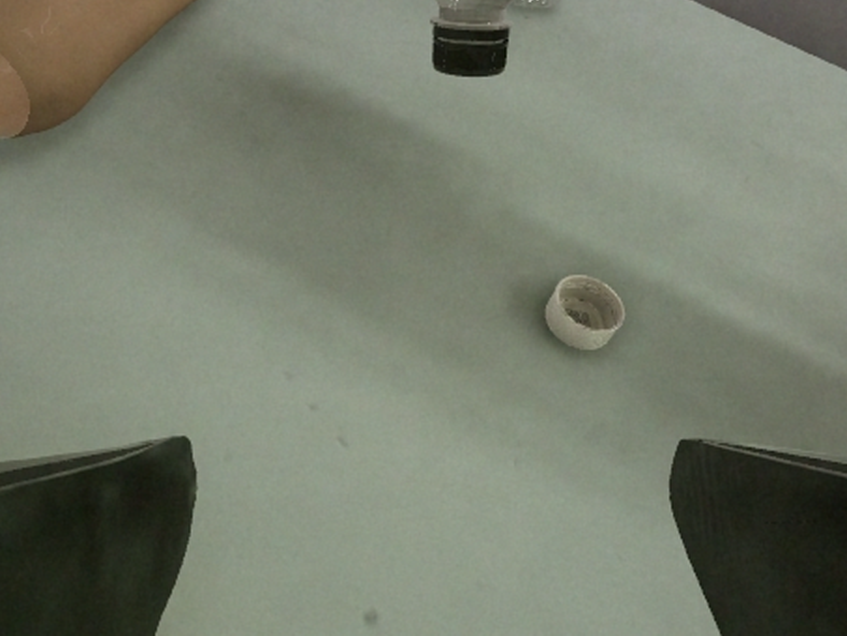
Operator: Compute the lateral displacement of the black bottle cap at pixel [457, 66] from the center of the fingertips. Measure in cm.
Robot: right by 1.4 centimetres
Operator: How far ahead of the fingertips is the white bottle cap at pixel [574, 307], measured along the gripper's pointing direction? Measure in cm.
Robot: 17.2 centimetres
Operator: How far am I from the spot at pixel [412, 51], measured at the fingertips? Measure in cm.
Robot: 34.4 centimetres
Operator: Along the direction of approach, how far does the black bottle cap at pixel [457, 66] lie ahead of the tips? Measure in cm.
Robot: 20.1 centimetres
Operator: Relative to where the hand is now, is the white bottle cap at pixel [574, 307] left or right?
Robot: right
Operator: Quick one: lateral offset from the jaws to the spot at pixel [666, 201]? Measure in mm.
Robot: right by 130 millimetres
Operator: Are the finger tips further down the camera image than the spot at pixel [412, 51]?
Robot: yes
